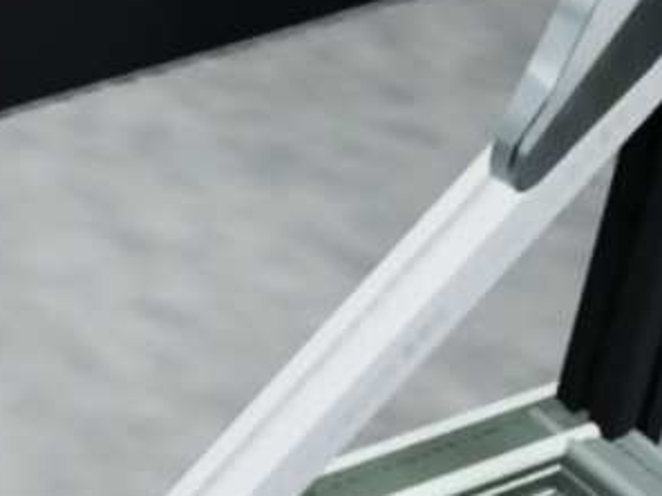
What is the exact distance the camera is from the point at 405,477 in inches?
69.09

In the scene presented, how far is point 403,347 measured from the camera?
166.7cm

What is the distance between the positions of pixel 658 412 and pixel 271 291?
275mm

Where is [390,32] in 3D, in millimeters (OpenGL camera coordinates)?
(43, 156, -2304)

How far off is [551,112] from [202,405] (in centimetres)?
155.3

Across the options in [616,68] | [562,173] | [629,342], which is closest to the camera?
[616,68]

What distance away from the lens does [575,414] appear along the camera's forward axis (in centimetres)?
183.8

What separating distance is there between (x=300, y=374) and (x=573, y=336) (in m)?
0.230

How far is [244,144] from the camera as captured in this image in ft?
6.991

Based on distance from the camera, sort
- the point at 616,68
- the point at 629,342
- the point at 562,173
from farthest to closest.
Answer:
1. the point at 629,342
2. the point at 562,173
3. the point at 616,68

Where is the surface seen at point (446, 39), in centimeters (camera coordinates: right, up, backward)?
(8.3, 15.1, -231.1)

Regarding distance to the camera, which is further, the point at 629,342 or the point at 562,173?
the point at 629,342

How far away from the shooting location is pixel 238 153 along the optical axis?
2119 mm

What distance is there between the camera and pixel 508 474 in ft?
5.865

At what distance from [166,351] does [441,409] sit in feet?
0.550

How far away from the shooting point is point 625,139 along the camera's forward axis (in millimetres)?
1686

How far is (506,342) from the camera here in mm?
1982

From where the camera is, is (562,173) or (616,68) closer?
(616,68)

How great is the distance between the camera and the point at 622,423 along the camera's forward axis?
182.0 centimetres

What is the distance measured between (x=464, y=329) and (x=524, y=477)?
204mm

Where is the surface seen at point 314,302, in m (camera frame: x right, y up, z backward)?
(-0.010, -0.034, -1.981)

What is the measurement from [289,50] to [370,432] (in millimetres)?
457
